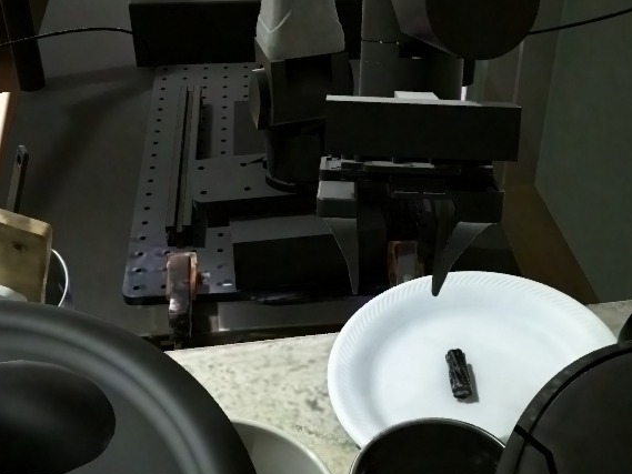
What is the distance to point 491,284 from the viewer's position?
0.78 metres

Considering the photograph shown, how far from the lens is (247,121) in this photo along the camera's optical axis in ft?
3.54

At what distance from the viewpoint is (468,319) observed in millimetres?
772

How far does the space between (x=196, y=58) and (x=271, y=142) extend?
0.44 meters

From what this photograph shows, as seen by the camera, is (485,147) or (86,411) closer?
(86,411)

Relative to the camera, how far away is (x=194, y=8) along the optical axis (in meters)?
1.23

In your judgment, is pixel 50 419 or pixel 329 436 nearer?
pixel 50 419

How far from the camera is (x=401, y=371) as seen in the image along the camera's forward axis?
732 mm

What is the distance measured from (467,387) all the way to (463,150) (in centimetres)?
29.5

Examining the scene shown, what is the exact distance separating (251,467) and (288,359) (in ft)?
1.71

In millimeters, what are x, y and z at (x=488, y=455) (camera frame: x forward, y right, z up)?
(451, 81, -103)

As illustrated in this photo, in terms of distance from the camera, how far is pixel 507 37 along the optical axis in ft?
1.47

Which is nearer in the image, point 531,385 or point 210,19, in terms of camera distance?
point 531,385

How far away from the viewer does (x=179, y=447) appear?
9.30 inches

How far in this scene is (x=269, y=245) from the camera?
873 millimetres

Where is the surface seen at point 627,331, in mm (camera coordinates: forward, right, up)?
(508, 165, -50)

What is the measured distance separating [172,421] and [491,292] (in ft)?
1.85
